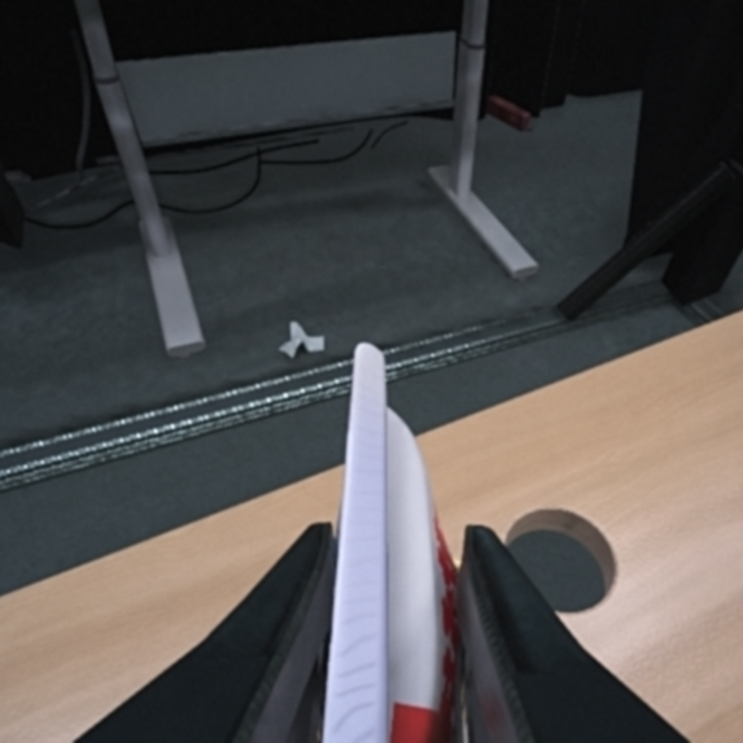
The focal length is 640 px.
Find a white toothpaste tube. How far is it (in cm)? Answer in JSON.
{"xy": [364, 681], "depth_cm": 6.5}
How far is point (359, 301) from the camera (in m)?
1.377
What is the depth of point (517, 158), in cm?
189.2
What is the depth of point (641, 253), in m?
1.251
